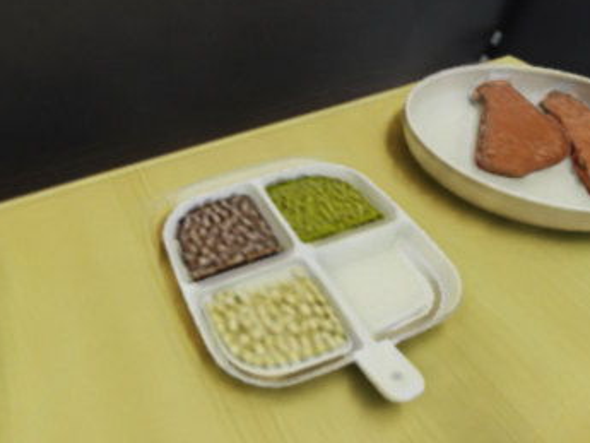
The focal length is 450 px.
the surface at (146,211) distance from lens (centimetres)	32.8
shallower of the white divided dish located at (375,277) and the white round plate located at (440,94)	white divided dish
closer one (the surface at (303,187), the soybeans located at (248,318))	soybeans located at (248,318)
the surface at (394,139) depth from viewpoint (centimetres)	41.5
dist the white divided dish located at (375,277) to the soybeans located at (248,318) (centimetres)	9.0
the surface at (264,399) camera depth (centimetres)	23.7
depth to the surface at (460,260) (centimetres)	31.7
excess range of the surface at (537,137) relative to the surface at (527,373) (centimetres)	13.3
